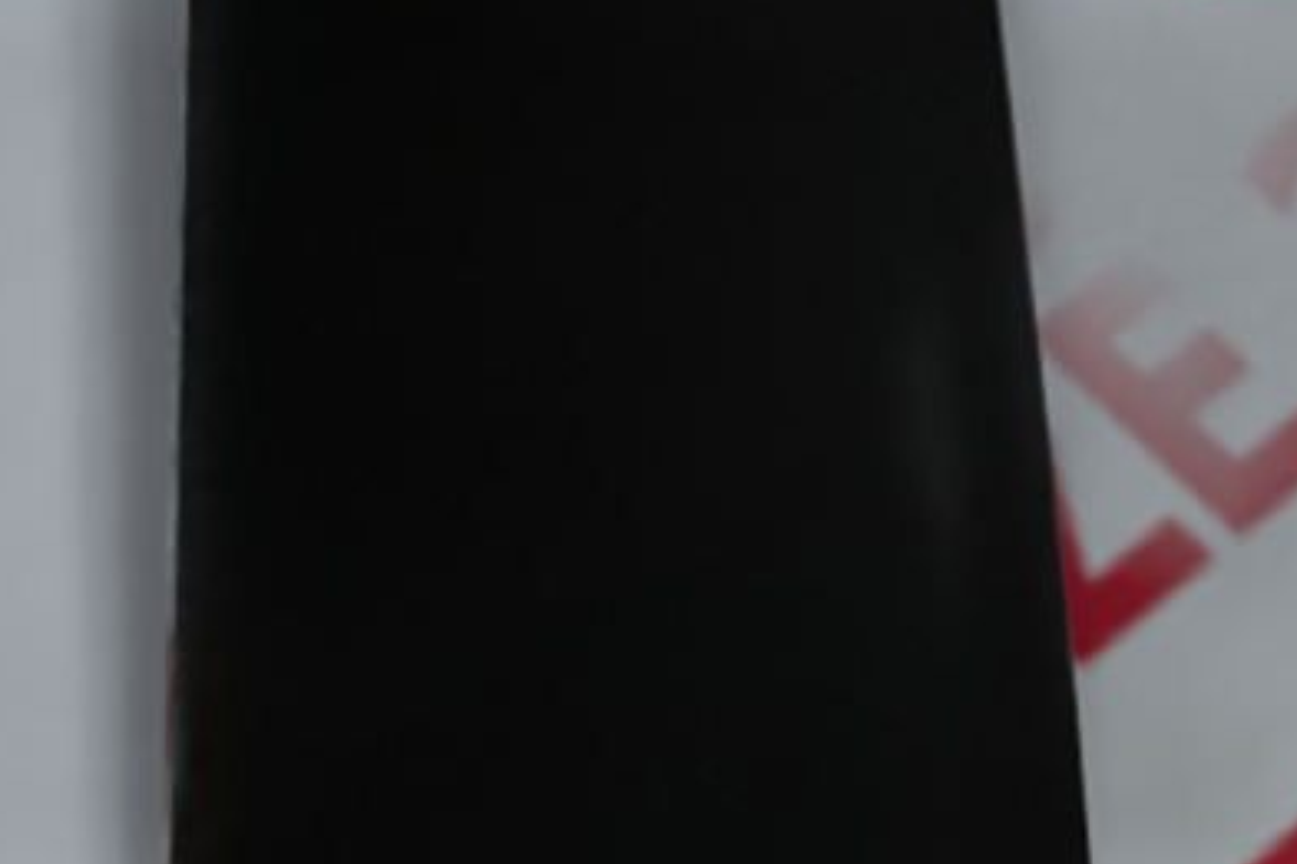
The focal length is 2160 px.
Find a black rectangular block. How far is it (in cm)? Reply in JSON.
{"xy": [775, 567], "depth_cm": 18.7}
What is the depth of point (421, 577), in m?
0.184
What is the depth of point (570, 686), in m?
0.183
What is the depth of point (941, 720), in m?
0.186
